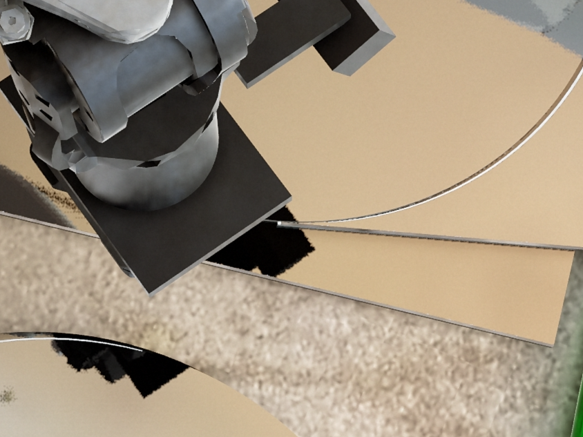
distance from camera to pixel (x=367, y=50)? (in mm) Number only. 818
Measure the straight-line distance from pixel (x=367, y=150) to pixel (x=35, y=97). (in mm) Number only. 345
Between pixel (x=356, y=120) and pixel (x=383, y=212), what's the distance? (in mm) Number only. 46
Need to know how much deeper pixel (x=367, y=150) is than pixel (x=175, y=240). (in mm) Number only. 209
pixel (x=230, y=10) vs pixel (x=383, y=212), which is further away pixel (x=383, y=212)
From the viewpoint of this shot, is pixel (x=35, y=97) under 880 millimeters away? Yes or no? yes
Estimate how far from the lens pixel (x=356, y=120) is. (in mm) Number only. 1007
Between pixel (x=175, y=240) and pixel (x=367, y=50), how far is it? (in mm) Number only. 105
